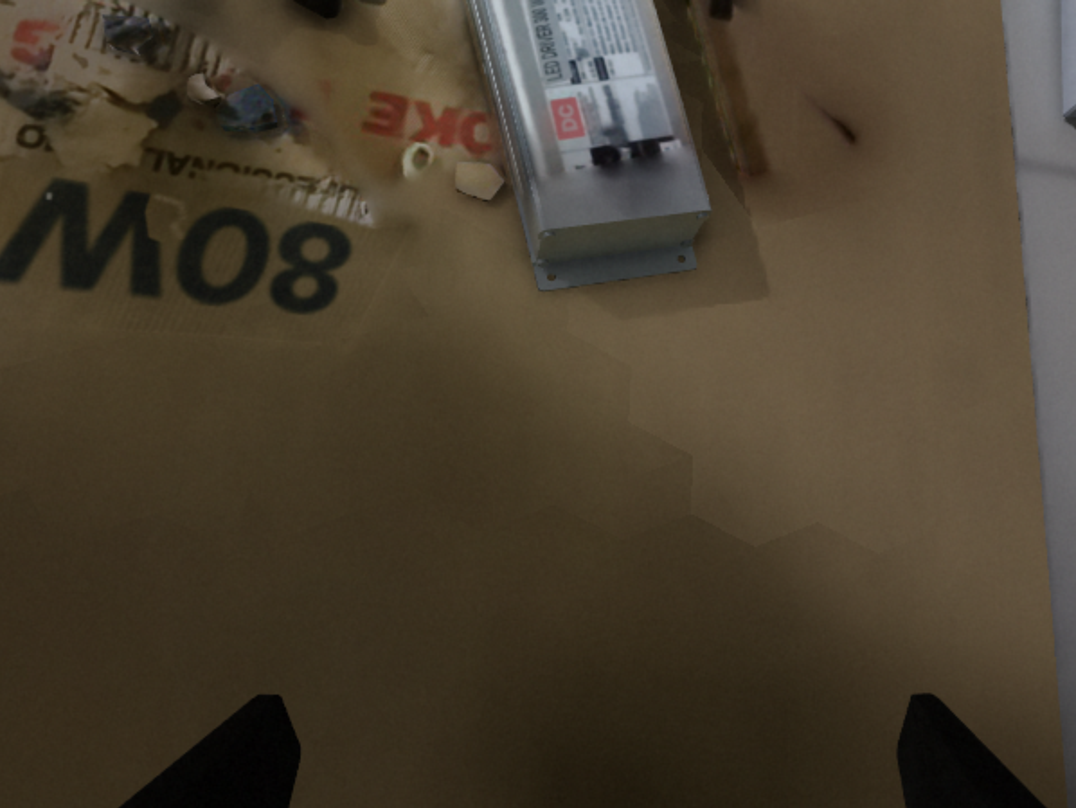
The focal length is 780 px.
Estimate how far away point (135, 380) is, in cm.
31.0
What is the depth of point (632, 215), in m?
0.337
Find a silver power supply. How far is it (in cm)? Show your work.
Position in the image: (589, 216)
Endpoints: (504, 154), (683, 109)
Size in the image = √((683 - 504)² + (154 - 109)²) = 185 px
Physical size ≈ 8.5 cm
Depth = focal length · physical size / size in the image = 780 · 8.5 / 185 = 35.8 cm
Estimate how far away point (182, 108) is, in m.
0.339
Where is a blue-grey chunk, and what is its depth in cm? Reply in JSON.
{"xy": [261, 116], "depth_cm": 34.1}
